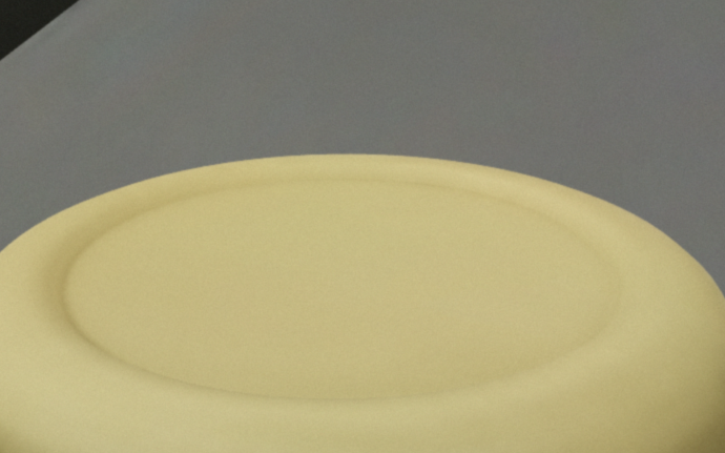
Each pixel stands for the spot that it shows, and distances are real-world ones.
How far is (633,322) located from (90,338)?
0.04 metres

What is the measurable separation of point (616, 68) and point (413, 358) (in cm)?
25.2

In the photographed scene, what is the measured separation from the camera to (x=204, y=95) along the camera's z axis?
35.8 centimetres

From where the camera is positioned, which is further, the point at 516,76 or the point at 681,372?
the point at 516,76

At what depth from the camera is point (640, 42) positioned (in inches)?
12.58

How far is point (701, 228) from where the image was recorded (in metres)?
0.30

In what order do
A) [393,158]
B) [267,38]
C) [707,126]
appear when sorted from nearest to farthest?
1. [393,158]
2. [707,126]
3. [267,38]

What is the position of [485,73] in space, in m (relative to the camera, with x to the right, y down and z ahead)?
(0.032, -0.040, 0.331)

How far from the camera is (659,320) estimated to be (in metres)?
0.08

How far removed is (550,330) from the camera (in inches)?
3.27

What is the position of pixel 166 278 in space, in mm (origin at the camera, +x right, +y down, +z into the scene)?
(-14, 4, 91)

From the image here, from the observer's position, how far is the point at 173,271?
3.62 inches

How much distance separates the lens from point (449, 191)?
108mm

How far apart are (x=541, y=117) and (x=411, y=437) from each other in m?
0.26

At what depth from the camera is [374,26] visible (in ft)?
1.14

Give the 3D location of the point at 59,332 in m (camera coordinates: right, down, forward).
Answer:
(-0.019, 0.007, 0.081)

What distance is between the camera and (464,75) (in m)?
0.33

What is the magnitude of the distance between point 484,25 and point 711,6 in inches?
2.28

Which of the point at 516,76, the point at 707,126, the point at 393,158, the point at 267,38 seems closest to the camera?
the point at 393,158

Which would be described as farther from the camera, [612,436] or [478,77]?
[478,77]

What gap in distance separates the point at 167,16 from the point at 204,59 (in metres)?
0.02

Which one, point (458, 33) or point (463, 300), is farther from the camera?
point (458, 33)

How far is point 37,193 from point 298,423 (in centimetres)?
30.9
